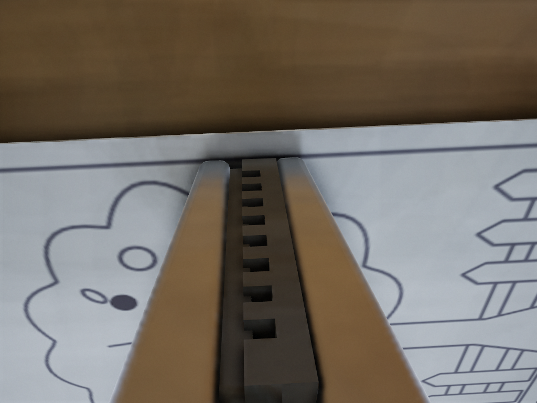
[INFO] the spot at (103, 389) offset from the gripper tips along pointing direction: 22 mm
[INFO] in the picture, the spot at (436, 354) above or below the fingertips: below
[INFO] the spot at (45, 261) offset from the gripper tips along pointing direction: 8 mm
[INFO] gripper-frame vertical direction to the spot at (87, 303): down
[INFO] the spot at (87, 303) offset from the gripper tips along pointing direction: 12 mm
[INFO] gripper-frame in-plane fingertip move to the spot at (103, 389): left 28 mm, then down 41 mm
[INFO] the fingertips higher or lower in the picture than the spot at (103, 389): higher
